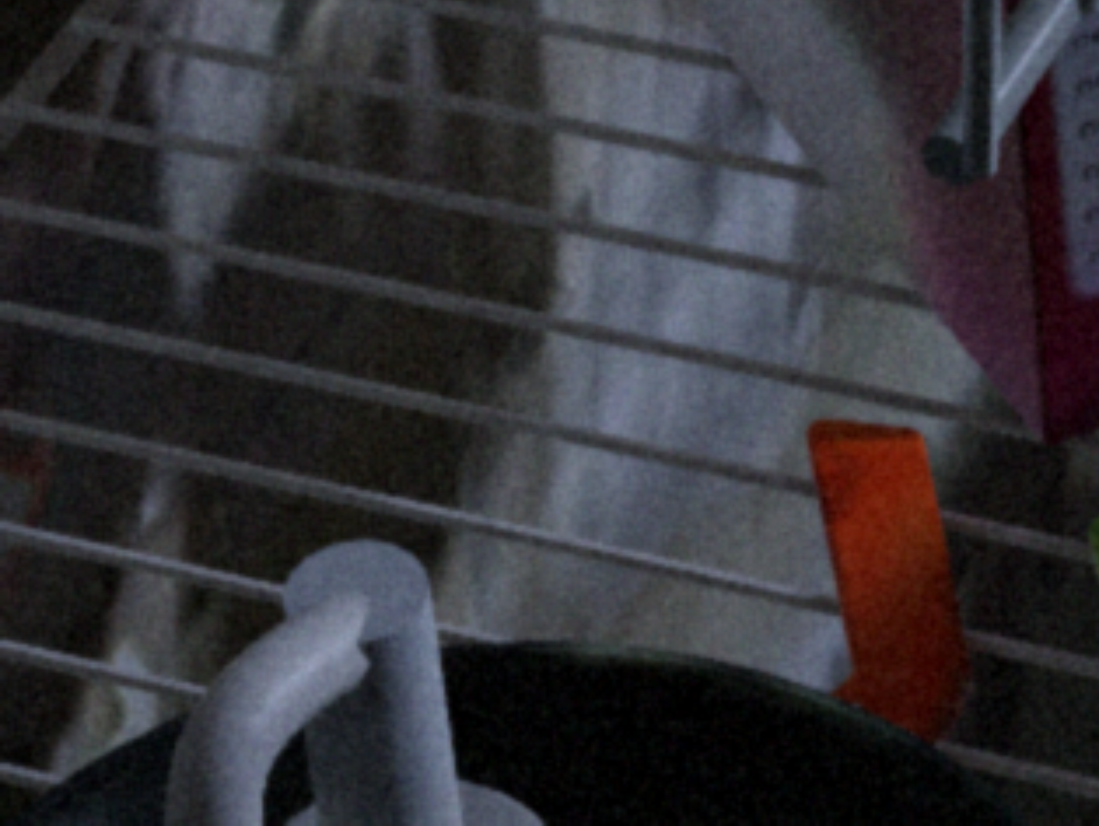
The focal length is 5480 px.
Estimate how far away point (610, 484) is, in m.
1.406
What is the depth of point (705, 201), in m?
1.421
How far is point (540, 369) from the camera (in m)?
1.344
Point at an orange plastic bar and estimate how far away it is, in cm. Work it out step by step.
Location: (932, 677)
Endpoints: (836, 586), (951, 575)
Apparent size = √((951 - 836)² + (586 - 575)²) = 116 px
Real size ≈ 2.0 cm
Depth = focal length · real size / apparent size = 5480 · 2.0 / 116 = 94.5 cm
